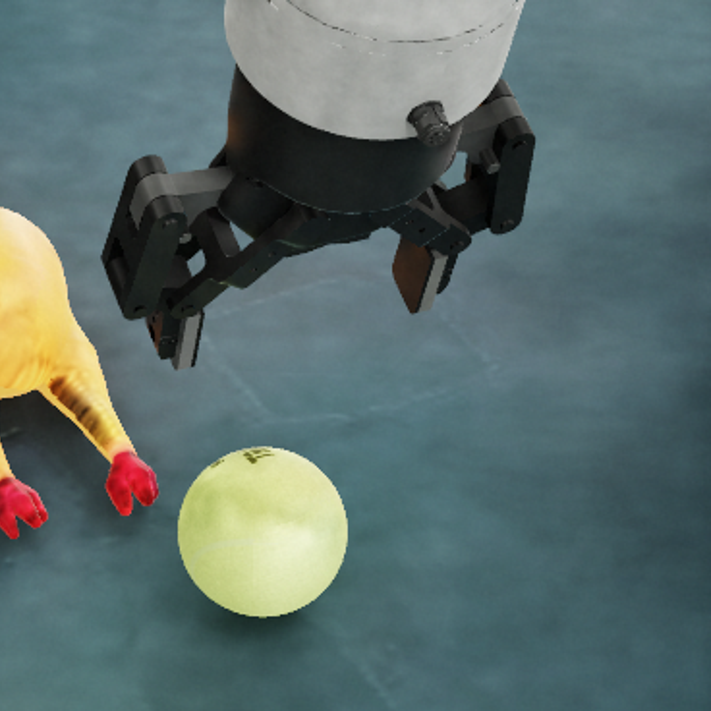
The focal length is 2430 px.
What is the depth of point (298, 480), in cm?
93.6
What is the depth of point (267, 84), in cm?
72.8
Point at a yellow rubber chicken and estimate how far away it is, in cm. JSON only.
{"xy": [14, 296], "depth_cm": 104.9}
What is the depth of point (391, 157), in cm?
74.8
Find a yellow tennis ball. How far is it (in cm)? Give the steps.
Pixel: (283, 543)
Endpoints: (177, 532), (347, 532)
Size in the image = 347 − 177 = 170 px
Real size ≈ 6.6 cm
Distance from the camera = focal length × real size / size in the image = 2430 × 6.6 / 170 = 94.3 cm
